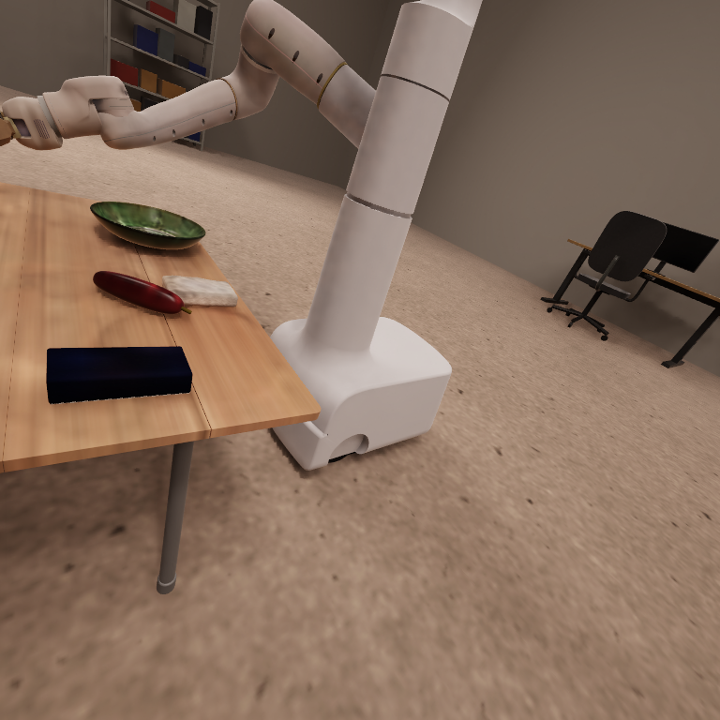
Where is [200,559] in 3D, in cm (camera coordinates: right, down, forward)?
(-30.7, 38.3, 71.1)

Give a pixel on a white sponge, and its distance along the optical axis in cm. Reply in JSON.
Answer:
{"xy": [226, 295], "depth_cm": 62.0}

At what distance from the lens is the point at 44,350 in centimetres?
40.7

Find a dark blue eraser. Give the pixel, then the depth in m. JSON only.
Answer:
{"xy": [126, 363], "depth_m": 0.390}

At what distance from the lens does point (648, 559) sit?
1144 millimetres

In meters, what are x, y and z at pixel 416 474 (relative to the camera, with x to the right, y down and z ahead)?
(0.171, 0.347, 1.118)

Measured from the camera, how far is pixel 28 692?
1.632 ft

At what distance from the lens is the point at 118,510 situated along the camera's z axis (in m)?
0.74

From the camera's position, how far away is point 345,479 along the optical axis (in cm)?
100.7

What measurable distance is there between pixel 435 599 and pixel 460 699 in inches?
6.60

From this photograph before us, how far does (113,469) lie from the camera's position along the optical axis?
2.653 ft

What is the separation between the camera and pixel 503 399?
1769 mm

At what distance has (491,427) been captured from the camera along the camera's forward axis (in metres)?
1.51

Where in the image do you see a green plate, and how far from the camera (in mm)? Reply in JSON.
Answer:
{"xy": [186, 234], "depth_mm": 821}

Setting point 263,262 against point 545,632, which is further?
point 263,262

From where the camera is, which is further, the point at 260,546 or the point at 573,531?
the point at 573,531

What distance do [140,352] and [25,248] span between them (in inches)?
14.16

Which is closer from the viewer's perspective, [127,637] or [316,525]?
[127,637]

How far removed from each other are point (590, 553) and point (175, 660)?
1.09m

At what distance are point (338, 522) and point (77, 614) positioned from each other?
1.629 ft
